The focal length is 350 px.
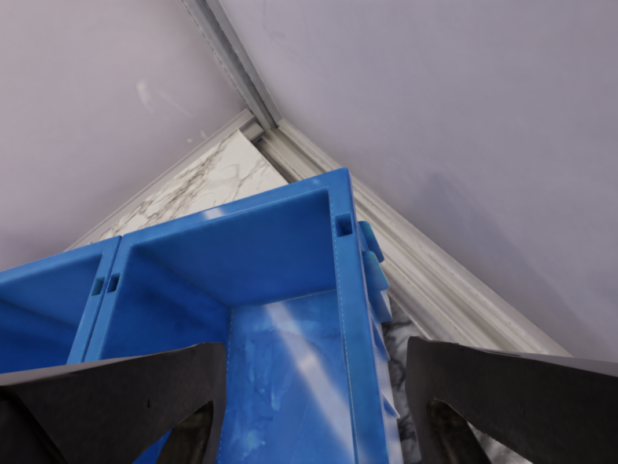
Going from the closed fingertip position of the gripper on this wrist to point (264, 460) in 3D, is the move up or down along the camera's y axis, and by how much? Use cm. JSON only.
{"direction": "down", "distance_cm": 11.7}

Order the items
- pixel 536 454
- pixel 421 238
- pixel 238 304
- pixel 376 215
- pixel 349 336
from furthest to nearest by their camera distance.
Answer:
1. pixel 376 215
2. pixel 421 238
3. pixel 238 304
4. pixel 349 336
5. pixel 536 454

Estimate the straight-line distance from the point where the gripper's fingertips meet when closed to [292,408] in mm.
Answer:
182

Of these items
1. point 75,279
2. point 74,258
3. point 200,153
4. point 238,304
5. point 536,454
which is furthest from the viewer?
point 200,153

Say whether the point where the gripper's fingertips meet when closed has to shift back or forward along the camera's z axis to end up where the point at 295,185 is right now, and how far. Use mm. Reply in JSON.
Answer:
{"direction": "forward", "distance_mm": 109}

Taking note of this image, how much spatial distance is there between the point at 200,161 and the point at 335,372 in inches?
12.28

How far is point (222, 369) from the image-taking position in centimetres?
7.4

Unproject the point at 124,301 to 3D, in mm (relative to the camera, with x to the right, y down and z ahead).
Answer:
(-107, 40, 199)

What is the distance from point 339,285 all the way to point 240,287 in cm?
13.8

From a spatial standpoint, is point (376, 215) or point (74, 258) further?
point (376, 215)

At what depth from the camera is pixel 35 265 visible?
24.3 cm

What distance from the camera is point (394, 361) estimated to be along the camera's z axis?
9.24 inches

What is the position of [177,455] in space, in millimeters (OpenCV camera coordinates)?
(-23, 39, 60)

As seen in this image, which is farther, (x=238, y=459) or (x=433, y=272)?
(x=433, y=272)

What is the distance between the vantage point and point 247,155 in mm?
409

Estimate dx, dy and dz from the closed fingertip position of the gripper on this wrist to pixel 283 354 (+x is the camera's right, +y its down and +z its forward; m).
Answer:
(-0.020, 0.059, 0.182)

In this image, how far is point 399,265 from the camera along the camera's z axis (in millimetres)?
312

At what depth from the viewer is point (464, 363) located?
0.05 meters

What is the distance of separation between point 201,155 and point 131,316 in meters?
0.31

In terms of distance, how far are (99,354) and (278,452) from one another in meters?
0.13

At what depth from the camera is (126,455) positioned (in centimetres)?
3.5

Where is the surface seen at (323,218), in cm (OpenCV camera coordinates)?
(0.8, -0.8, 20.1)

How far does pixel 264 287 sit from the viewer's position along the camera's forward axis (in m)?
0.27

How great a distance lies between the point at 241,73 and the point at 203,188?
0.494ft

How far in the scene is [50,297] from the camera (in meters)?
0.27

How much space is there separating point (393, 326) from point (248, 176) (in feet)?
0.75

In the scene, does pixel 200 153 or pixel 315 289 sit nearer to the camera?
pixel 315 289
